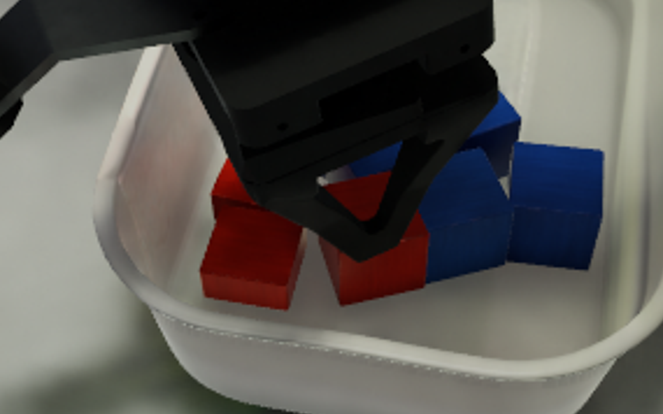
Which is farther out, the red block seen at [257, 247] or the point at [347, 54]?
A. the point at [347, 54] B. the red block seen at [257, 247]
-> B. the red block seen at [257, 247]
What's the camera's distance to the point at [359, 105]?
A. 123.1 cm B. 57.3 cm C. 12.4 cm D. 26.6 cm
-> D. 26.6 cm
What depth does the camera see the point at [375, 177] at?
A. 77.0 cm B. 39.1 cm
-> B. 39.1 cm
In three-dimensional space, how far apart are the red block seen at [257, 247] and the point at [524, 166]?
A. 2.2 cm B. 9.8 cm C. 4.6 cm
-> B. 9.8 cm
